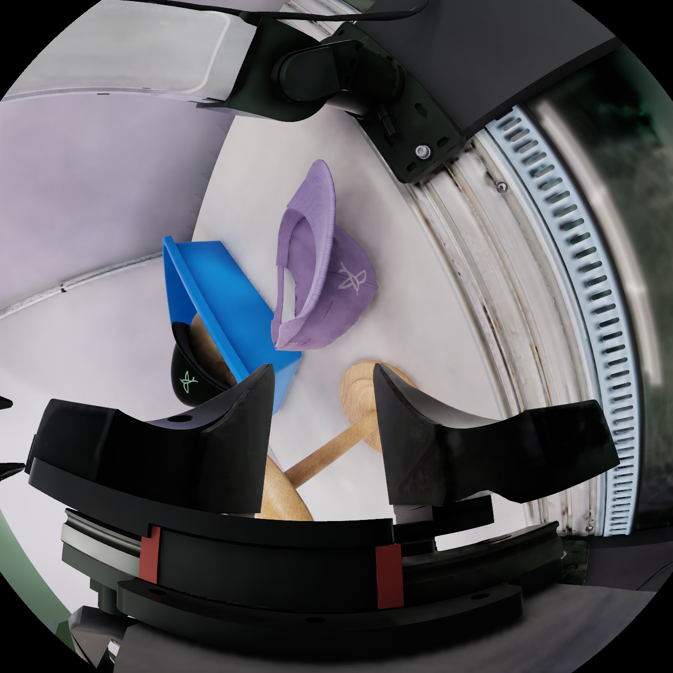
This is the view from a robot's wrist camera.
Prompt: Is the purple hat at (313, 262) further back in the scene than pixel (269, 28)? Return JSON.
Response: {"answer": true}

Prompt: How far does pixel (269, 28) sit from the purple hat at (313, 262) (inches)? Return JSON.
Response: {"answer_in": 11.2}

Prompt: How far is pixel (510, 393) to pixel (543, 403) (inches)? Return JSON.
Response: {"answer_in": 1.4}

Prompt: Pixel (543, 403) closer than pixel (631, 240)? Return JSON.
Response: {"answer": false}

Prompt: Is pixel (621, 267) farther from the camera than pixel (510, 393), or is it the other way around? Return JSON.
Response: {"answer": "pixel (510, 393)"}

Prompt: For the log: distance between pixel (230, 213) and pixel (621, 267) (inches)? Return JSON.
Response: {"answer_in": 23.2}

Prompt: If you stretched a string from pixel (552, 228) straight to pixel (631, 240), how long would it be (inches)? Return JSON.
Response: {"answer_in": 2.6}

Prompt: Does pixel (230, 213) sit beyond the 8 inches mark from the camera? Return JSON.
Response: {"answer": true}

